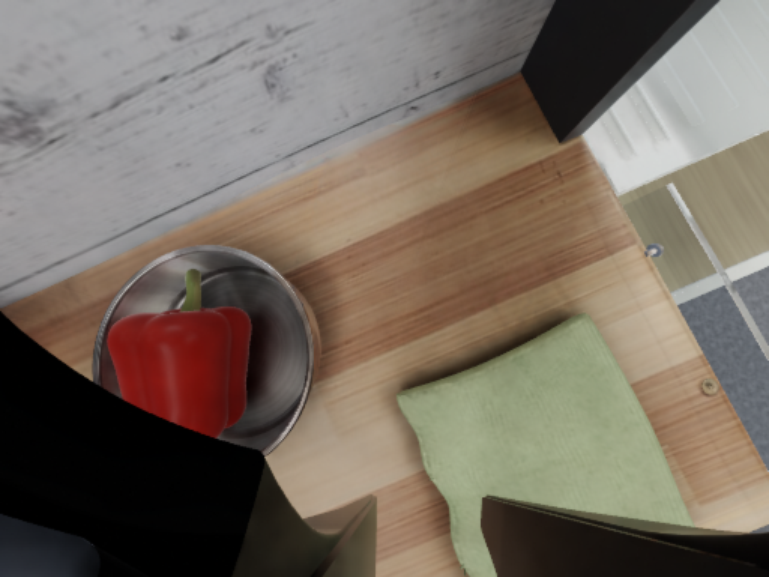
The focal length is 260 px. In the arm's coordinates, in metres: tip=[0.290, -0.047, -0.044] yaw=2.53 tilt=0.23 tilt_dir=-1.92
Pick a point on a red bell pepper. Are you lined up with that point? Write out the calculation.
Red bell pepper: at (203, 379)
Where the gripper would land: (420, 448)
Error right in the image ≈ -0.085 m
Error up in the image ≈ 0.038 m
Image right, in the arm's axes = (cos(yaw), sin(yaw)) = (cos(2.53), sin(2.53)) = (-0.819, 0.574)
Image up, in the arm's axes = (-sin(yaw), cos(yaw)) = (-0.574, -0.819)
Move = error right × image right + error up × image up = -0.085 × (-0.819, 0.574) + 0.038 × (-0.574, -0.819) = (0.048, -0.080) m
Goal = tip + move = (0.290, -0.047) + (0.048, -0.080) = (0.338, -0.127) m
Distance to move = √(0.048² + (-0.080)²) = 0.093 m
Lined up (within 0.02 m)? 0.093 ≥ 0.02, so no
